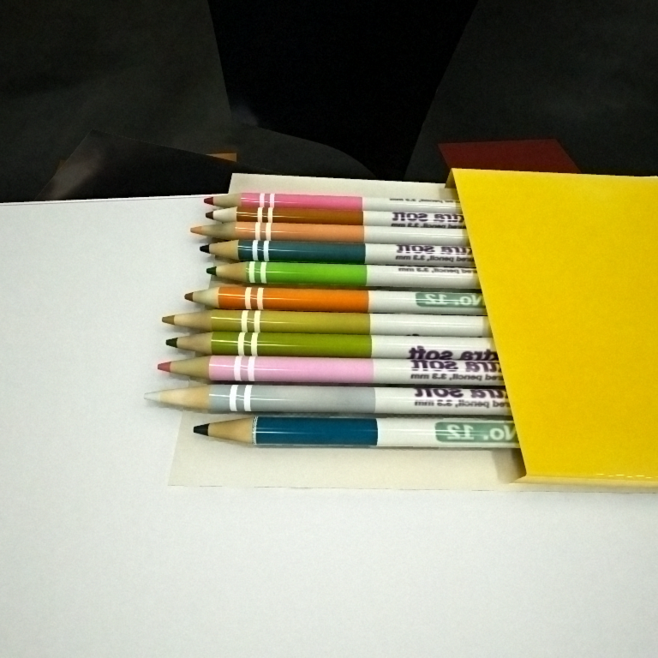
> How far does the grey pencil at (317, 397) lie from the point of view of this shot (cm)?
10.1 cm
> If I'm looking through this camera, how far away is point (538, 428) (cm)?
9.7 cm
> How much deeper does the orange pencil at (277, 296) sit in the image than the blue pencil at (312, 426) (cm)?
2.2 cm
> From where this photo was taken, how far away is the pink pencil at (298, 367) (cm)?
10.6 cm
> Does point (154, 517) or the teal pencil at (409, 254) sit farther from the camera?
The teal pencil at (409, 254)
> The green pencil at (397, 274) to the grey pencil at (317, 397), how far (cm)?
5.1 cm
